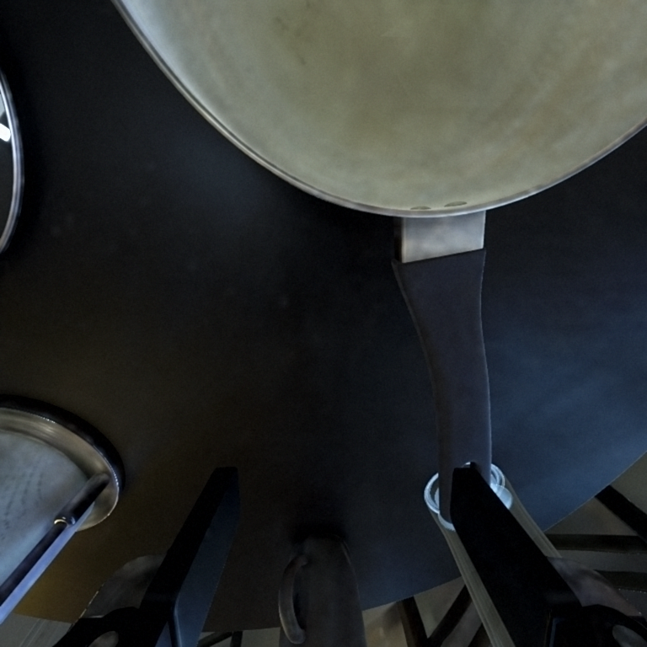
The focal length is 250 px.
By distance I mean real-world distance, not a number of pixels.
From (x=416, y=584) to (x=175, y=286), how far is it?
527 millimetres

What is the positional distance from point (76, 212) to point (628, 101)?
31.5 cm

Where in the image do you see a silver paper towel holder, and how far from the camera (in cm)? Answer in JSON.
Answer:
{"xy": [77, 433], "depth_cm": 22.1}

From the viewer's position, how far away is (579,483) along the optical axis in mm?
305

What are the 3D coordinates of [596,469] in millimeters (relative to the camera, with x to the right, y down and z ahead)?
(329, 176, 297)

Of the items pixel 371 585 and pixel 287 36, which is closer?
pixel 287 36

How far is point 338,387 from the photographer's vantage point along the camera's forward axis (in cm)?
23.2

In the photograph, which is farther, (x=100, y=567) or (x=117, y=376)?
(x=100, y=567)

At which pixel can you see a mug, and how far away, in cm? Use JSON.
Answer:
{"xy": [334, 605], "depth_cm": 24.5}

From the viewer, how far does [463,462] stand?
145 mm

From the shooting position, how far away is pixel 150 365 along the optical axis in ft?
0.699

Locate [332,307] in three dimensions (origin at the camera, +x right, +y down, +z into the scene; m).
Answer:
(0.007, -0.013, 0.202)

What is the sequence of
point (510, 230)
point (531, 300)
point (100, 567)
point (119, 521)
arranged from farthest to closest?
point (100, 567) > point (119, 521) > point (531, 300) > point (510, 230)

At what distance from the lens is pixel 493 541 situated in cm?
6.4

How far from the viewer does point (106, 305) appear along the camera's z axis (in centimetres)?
19.2

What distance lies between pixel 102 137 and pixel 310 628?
0.425 metres

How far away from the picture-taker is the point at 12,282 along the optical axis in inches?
7.16

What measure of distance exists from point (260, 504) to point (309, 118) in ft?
1.207

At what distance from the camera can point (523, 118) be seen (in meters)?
0.150
